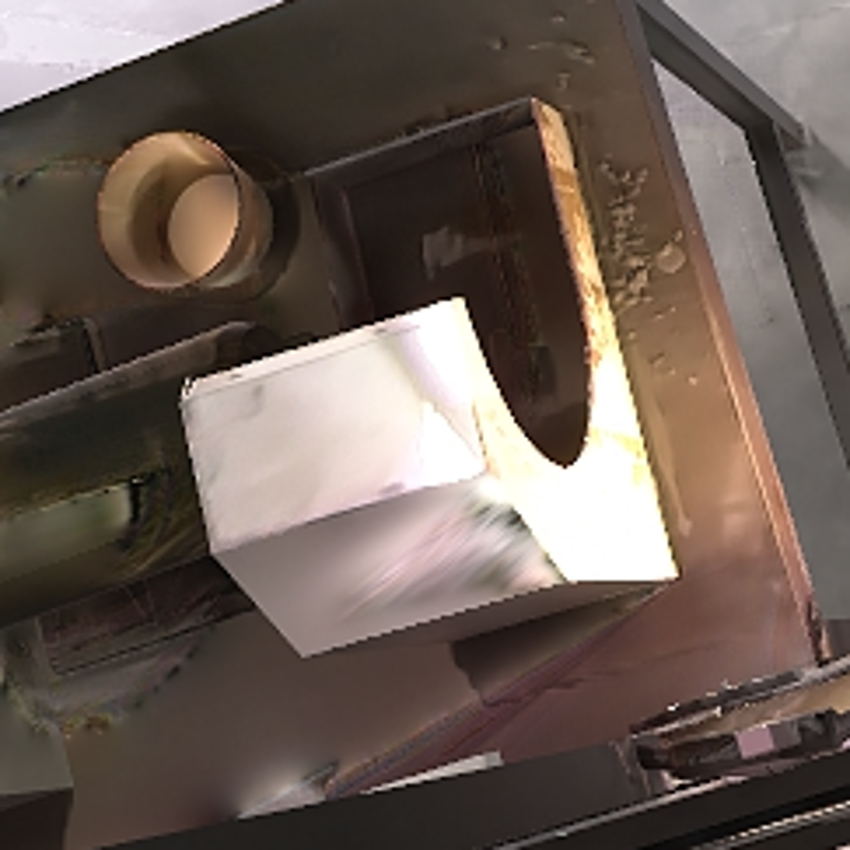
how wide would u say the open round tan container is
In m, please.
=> 0.13
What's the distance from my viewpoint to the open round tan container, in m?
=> 1.81
